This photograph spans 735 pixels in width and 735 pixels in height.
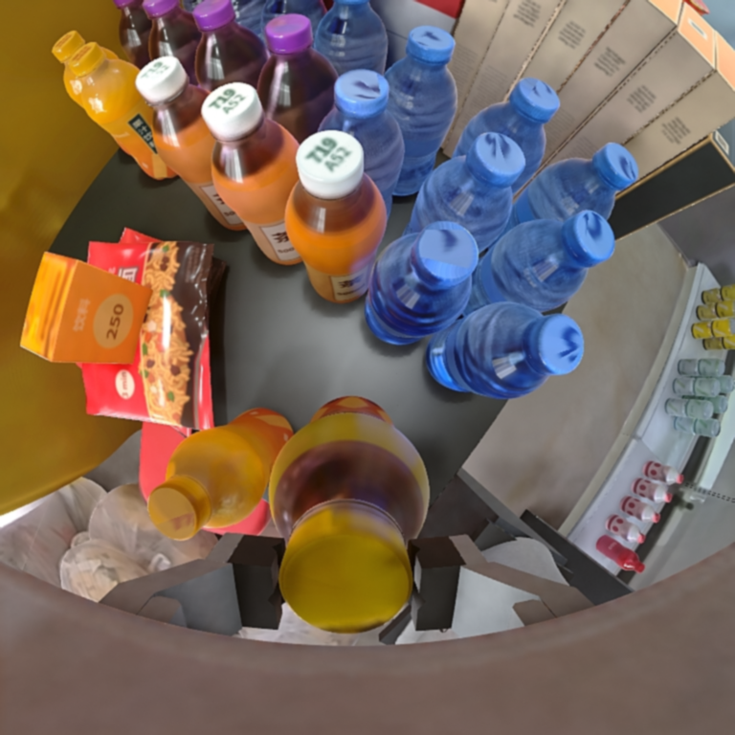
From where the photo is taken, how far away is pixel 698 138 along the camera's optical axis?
133 millimetres

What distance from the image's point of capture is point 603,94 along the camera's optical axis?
17.2 cm

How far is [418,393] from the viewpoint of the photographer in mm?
363

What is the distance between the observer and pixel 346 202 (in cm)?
16.8

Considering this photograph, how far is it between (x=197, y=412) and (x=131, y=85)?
1.023 feet

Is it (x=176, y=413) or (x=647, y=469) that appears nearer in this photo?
(x=176, y=413)

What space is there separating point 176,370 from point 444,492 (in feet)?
1.428

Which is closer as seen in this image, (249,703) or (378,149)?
(249,703)

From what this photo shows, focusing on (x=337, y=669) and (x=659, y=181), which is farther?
(x=659, y=181)

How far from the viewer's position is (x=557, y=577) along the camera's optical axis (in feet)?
0.949

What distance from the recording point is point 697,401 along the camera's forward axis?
0.869m

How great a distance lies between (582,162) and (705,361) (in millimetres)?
1271

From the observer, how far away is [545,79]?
7.70 inches

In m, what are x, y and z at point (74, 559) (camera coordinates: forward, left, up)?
(0.669, 0.832, -0.544)

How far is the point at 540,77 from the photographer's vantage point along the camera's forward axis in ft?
0.645

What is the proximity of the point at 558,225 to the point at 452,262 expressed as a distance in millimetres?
99

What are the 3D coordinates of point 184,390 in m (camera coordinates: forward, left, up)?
(0.293, 0.165, -0.021)
